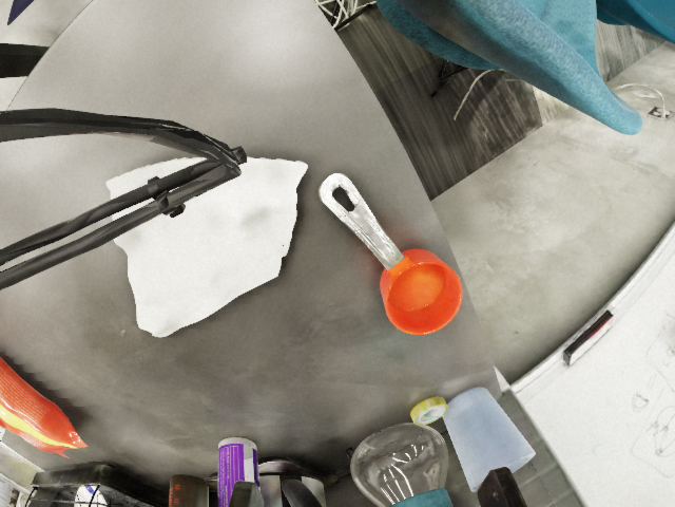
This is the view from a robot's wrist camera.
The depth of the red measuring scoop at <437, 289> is 22.2 cm.
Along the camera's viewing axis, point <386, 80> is 92.6 cm out.
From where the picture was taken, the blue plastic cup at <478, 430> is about 28.7 cm away.
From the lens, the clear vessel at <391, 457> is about 29.3 cm away.
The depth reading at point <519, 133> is 111.3 cm.
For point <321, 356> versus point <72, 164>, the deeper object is point <321, 356>.
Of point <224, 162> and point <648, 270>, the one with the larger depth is point <648, 270>.
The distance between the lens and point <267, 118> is 15.5 cm.
